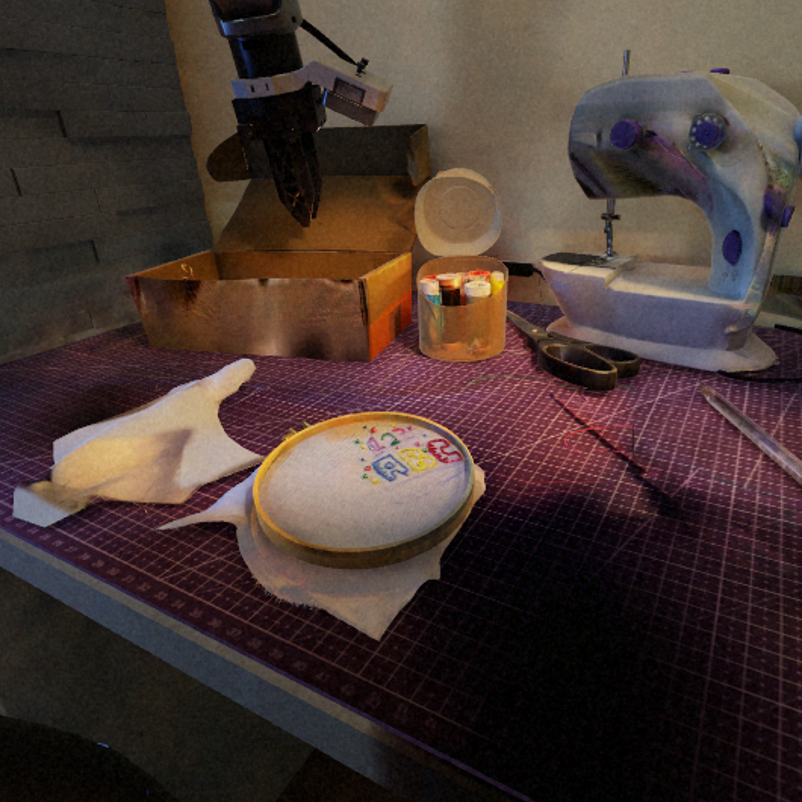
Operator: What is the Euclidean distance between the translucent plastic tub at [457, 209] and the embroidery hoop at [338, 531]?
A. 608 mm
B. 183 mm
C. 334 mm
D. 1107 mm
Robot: C
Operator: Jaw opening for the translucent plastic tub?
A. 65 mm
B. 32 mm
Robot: A
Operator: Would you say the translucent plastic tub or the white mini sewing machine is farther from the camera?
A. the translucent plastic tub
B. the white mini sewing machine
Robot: A
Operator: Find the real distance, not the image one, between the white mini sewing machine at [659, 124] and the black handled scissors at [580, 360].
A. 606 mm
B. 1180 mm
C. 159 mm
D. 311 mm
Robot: C
